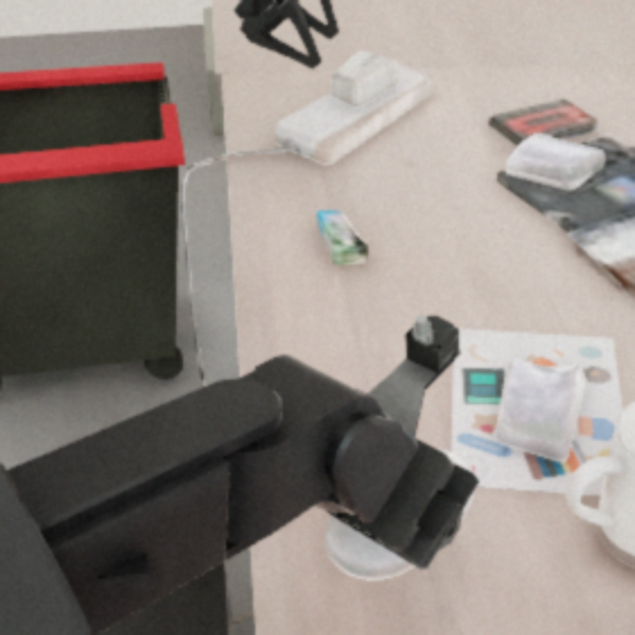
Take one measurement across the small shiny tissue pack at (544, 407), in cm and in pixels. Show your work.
Physical size ≈ 6.7 cm
Edge pixels: (501, 398), (578, 415)
Size in pixels = √((578 − 501)² + (415 − 398)²) = 79 px
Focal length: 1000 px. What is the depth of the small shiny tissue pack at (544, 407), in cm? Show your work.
Distance = focal length × physical size ÷ size in pixels = 1000 × 6.7 ÷ 79 = 84.8 cm
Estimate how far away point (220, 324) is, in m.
2.250
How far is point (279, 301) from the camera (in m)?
1.016
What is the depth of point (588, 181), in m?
1.155
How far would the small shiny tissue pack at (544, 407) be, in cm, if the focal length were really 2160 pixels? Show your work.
Distance = focal length × physical size ÷ size in pixels = 2160 × 6.7 ÷ 79 = 183.2 cm
